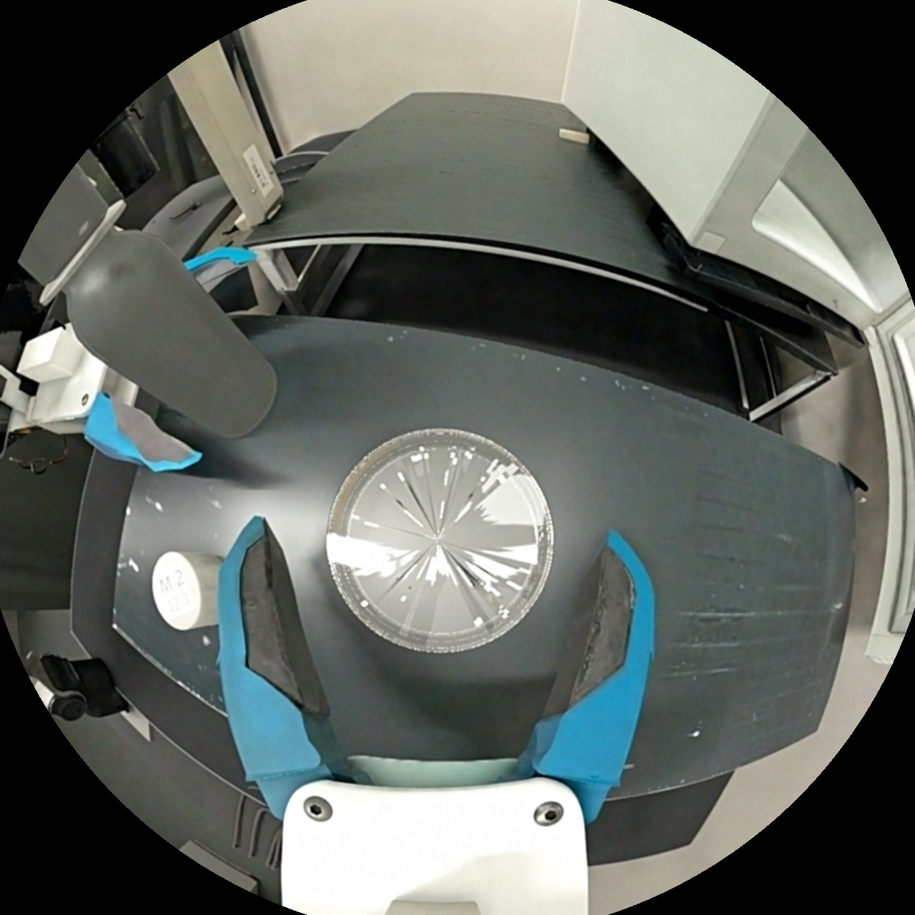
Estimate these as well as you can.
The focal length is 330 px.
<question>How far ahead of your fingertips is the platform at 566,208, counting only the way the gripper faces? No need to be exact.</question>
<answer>22 cm from the fingertips.</answer>
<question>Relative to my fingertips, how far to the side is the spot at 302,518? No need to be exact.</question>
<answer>Roughly 7 cm left.</answer>
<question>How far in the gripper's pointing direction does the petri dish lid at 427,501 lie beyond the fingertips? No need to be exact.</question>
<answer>Approximately 1 cm.</answer>
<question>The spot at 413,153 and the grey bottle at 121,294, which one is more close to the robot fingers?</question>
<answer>Closer one's the grey bottle at 121,294.</answer>
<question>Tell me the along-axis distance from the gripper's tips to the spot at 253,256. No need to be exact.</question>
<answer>The spot at 253,256: 9 cm.</answer>
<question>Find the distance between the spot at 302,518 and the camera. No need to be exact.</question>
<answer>Somewhere near 15 cm.</answer>
